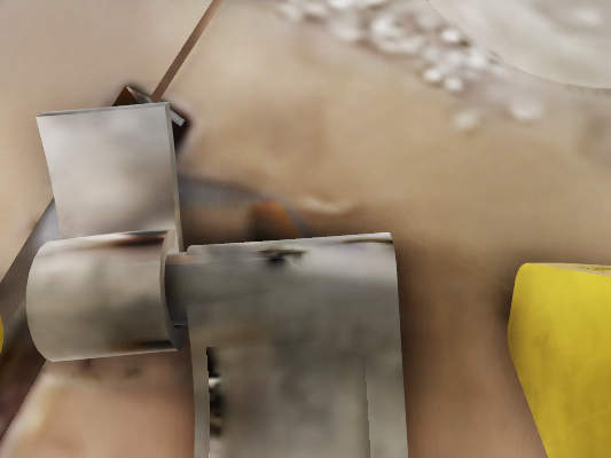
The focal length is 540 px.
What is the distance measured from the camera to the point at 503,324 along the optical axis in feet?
0.282

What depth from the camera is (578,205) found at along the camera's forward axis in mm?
89

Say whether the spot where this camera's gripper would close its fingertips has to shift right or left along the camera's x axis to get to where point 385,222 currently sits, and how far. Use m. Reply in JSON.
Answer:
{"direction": "right", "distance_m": 0.021}

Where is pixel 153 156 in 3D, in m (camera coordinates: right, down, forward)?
(-0.022, -0.010, 0.077)

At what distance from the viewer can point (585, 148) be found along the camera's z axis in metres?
0.091

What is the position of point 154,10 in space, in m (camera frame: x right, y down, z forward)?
(-0.027, -0.039, 0.096)

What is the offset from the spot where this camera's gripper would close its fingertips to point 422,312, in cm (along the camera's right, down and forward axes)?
(2.7, 0.2, 0.5)

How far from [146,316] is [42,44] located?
56 millimetres

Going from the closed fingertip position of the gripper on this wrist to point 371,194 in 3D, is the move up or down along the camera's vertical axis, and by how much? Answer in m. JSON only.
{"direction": "up", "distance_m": 0.017}

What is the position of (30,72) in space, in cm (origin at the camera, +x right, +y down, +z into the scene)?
(-4.8, -2.7, 9.4)

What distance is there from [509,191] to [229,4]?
6.0 cm

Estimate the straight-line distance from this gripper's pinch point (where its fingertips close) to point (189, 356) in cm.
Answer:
1.5

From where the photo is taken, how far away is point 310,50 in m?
0.095

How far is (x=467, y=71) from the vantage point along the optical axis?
3.70 inches

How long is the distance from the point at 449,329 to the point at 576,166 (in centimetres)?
3.5

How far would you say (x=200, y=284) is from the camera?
75mm

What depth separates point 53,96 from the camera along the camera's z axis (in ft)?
0.305

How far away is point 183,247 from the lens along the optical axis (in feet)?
0.285

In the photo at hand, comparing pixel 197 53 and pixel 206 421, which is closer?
pixel 206 421

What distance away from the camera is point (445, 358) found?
0.085 m

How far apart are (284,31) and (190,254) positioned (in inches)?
1.77

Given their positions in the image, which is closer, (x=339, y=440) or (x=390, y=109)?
(x=339, y=440)
